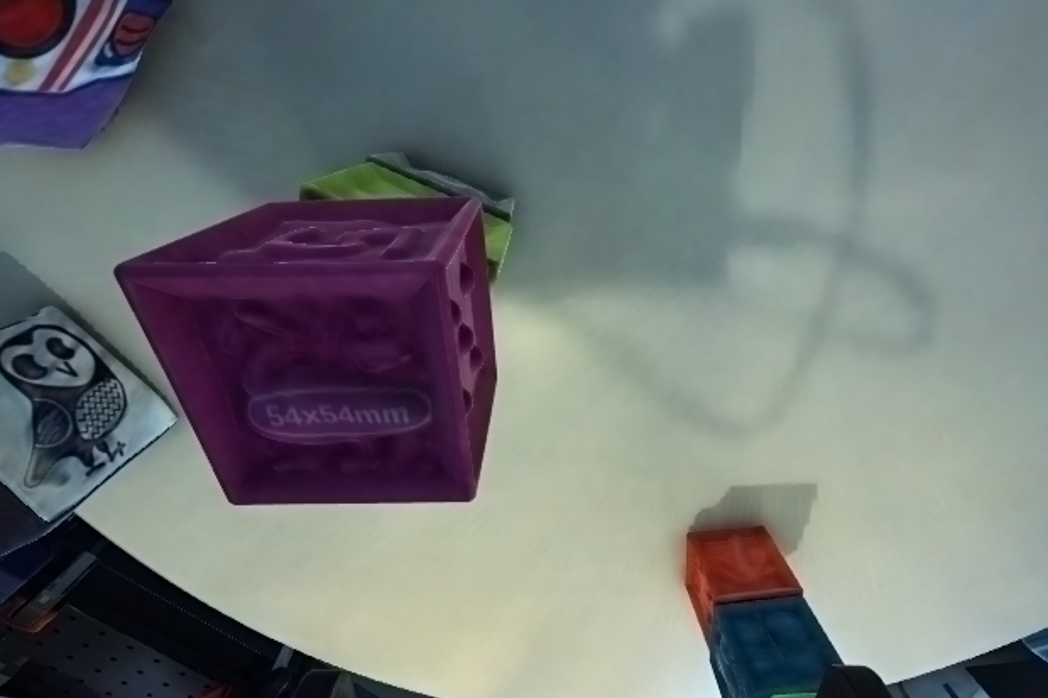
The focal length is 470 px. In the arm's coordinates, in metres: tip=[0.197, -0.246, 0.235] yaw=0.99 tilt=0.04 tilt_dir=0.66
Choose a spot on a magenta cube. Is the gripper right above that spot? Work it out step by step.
Magenta cube: at (272, 374)
Spot straight below the gripper: (547, 329)
Gap right in the image ≈ -0.059 m
Gap up in the image ≈ 0.052 m (measured in the arm's xy plane; from this camera angle, the point appears below the landing spot)
Image right, in the arm's axes = (cos(yaw), sin(yaw)) = (cos(0.99), sin(0.99)) = (0.549, 0.836)
Image up, in the arm's axes = (-sin(yaw), cos(yaw)) = (-0.836, 0.549)
Move = gap right × image right + gap up × image up = -0.059 × (0.549, 0.836) + 0.052 × (-0.836, 0.549) = (-0.076, -0.021) m
New position = tip + move = (0.197, -0.246) + (-0.076, -0.021) = (0.121, -0.267) m
Distance to move = √((-0.076)² + (-0.021)²) = 0.079 m
Lined up (within 0.02 m)? 0.079 ≥ 0.02, so no
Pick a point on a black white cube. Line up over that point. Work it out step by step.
Black white cube: at (14, 475)
Spot straight below the gripper: (547, 329)
Gap right in the image ≈ -0.225 m
Gap up in the image ≈ -0.031 m
Image right, in the arm's axes = (cos(yaw), sin(yaw)) = (cos(0.99), sin(0.99)) = (0.549, 0.836)
Image up, in the arm's axes = (-sin(yaw), cos(yaw)) = (-0.836, 0.549)
Move = gap right × image right + gap up × image up = -0.225 × (0.549, 0.836) + (-0.031) × (-0.836, 0.549) = (-0.098, -0.205) m
New position = tip + move = (0.197, -0.246) + (-0.098, -0.205) = (0.099, -0.451) m
Distance to move = √((-0.098)² + (-0.205)²) = 0.227 m
Lined up before moving (within 0.02 m)? 0.227 ≥ 0.02, so no
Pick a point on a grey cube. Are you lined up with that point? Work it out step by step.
Grey cube: at (448, 185)
Spot straight below the gripper: (547, 329)
Gap right in the image ≈ -0.041 m
Gap up in the image ≈ 0.076 m
Image right, in the arm's axes = (cos(yaw), sin(yaw)) = (cos(0.99), sin(0.99)) = (0.549, 0.836)
Image up, in the arm's axes = (-sin(yaw), cos(yaw)) = (-0.836, 0.549)
Move = gap right × image right + gap up × image up = -0.041 × (0.549, 0.836) + 0.076 × (-0.836, 0.549) = (-0.086, 0.007) m
New position = tip + move = (0.197, -0.246) + (-0.086, 0.007) = (0.111, -0.239) m
Distance to move = √((-0.086)² + 0.007²) = 0.086 m
Lined up (within 0.02 m)? 0.086 ≥ 0.02, so no
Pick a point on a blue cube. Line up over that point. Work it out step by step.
Blue cube: at (766, 641)
Spot straight below the gripper: (547, 329)
Gap right in the image ≈ 0.119 m
Gap up in the image ≈ -0.156 m
Image right, in the arm's axes = (cos(yaw), sin(yaw)) = (cos(0.99), sin(0.99)) = (0.549, 0.836)
Image up, in the arm's axes = (-sin(yaw), cos(yaw)) = (-0.836, 0.549)
Move = gap right × image right + gap up × image up = 0.119 × (0.549, 0.836) + (-0.156) × (-0.836, 0.549) = (0.196, 0.014) m
New position = tip + move = (0.197, -0.246) + (0.196, 0.014) = (0.393, -0.232) m
Distance to move = √(0.196² + 0.014²) = 0.196 m
Lined up before moving (within 0.02 m)? 0.196 ≥ 0.02, so no
